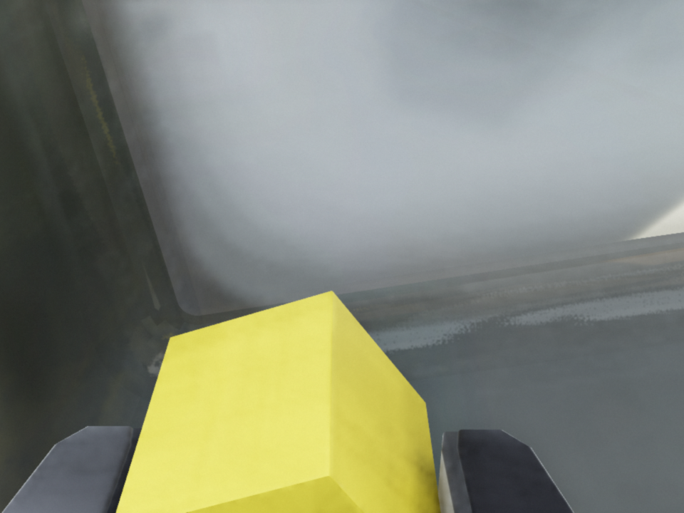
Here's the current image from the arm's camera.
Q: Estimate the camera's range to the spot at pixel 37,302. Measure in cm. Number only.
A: 18.0
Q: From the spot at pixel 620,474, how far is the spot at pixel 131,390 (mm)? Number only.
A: 108
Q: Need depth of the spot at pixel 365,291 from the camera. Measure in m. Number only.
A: 0.209
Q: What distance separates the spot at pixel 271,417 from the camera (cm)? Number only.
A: 10.6
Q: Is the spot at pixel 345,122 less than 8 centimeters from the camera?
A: No
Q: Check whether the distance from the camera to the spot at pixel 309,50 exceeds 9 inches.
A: No
